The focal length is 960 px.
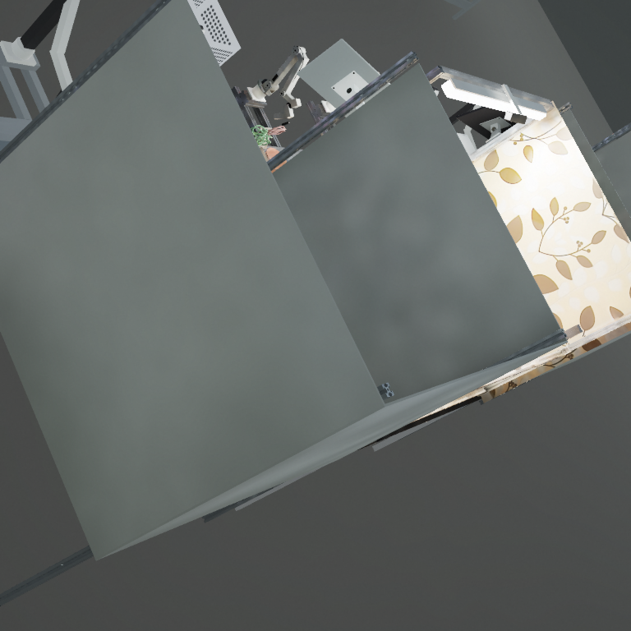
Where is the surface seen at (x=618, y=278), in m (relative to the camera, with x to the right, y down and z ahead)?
(1.372, -0.169, 4.351)

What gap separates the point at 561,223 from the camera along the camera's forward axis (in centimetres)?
446.6

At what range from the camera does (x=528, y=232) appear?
455.4 cm

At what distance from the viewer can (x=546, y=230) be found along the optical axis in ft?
14.78

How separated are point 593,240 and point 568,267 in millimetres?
171

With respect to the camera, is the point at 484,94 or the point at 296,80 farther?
the point at 296,80

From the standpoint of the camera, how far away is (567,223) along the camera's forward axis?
4.45 meters

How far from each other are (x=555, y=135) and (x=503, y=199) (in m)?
0.38

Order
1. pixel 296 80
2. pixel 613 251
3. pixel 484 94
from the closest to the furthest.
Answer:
pixel 484 94, pixel 296 80, pixel 613 251

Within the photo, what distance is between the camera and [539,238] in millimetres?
4528

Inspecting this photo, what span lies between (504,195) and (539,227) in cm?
23.8

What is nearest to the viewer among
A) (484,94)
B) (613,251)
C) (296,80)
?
(484,94)

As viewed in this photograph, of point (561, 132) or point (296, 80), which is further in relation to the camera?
point (561, 132)

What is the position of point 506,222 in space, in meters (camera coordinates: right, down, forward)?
(0.917, -0.447, 4.608)

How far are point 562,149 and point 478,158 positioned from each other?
0.41 meters

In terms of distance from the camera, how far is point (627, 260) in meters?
4.32

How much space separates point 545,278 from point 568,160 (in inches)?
21.94

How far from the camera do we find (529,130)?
451.6 cm

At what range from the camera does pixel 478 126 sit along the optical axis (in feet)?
15.64

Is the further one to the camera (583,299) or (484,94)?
(583,299)

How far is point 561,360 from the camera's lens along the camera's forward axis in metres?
4.52

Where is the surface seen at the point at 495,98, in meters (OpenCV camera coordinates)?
(0.713, -0.863, 3.816)

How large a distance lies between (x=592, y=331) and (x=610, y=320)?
96 mm
